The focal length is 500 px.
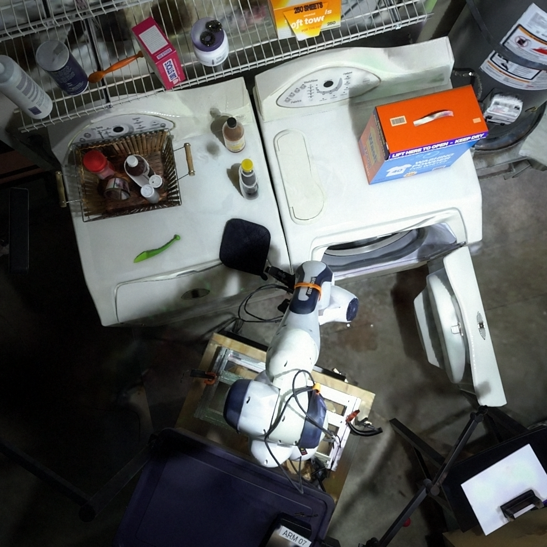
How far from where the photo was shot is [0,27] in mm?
1446

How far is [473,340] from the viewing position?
1.67 metres

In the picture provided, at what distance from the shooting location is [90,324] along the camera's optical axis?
8.375 feet

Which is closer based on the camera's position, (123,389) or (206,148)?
(206,148)

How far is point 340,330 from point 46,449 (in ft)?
5.20

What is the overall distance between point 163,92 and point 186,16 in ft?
1.26

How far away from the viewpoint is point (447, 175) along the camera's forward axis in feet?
5.58

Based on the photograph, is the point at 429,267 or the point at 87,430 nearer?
the point at 429,267

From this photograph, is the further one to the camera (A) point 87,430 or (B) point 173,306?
(A) point 87,430

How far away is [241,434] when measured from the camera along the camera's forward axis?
5.438ft

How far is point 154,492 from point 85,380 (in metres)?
1.16

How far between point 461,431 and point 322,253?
1391mm

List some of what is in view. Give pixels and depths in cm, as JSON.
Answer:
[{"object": "dispenser lid", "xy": [289, 166], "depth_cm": 169.3}, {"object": "detergent box", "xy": [422, 130], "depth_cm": 140.9}, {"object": "machine door", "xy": [449, 308], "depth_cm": 176.1}, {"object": "dark pot holder", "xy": [242, 238], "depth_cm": 167.1}, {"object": "wicker basket", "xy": [122, 210], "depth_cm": 168.4}, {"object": "white bottle", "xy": [21, 96], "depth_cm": 127.1}]

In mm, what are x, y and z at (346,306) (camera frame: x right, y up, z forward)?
(195, -87, 1330)

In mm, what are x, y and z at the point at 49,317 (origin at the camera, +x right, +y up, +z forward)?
(-1147, -226, 2556)

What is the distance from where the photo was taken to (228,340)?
1.73 m

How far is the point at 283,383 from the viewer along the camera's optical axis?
39.93 inches

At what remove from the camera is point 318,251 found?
172.7 cm
